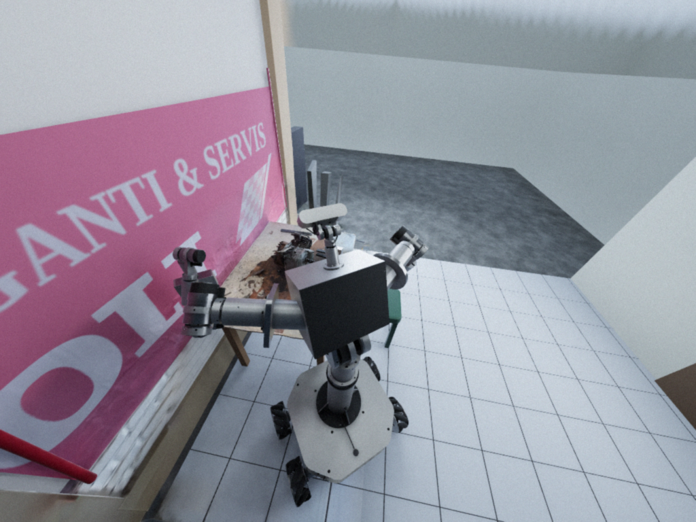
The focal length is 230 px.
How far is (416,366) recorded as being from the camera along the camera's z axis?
1776 millimetres

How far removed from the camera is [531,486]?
51.38 inches

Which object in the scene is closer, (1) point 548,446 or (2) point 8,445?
(2) point 8,445

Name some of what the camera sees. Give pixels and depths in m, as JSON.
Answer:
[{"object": "grey metal engine block", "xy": [285, 259], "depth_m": 1.406}]

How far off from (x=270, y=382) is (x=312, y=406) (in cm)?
51.4

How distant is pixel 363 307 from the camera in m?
0.738

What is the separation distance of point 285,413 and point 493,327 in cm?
188.1

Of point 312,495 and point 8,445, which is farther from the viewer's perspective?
point 312,495

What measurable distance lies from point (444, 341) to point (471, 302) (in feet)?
2.025

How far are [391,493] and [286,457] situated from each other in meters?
0.611

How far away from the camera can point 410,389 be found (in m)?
1.650

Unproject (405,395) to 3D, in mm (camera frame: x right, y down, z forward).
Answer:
(407, 951, 1617)

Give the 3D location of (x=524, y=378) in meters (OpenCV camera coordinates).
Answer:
(1.363, 0.911, 1.764)

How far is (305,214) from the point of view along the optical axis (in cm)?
66.8

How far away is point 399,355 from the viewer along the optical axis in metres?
1.832

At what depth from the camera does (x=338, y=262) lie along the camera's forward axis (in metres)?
0.732

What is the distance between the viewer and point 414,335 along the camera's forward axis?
198.0 centimetres

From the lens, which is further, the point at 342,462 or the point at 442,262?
the point at 442,262
